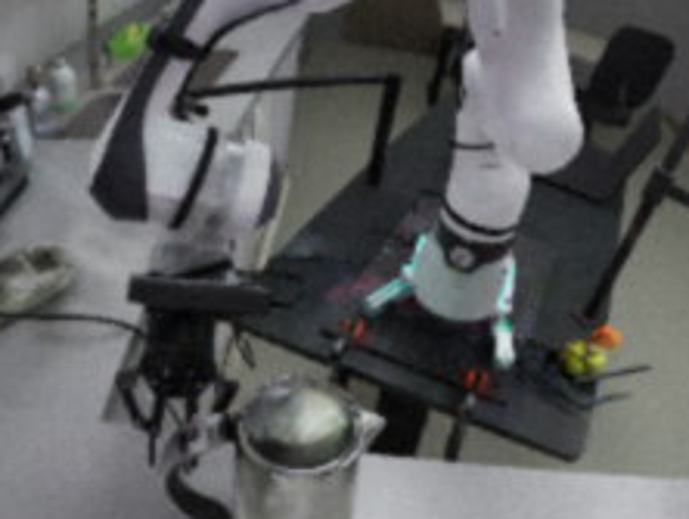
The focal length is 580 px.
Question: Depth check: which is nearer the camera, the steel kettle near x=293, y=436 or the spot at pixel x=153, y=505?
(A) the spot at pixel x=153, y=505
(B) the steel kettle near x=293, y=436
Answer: (B)

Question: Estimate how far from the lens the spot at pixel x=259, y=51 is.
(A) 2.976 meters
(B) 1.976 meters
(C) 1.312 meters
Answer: (B)

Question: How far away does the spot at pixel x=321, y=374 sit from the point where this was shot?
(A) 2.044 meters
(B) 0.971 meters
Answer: (A)

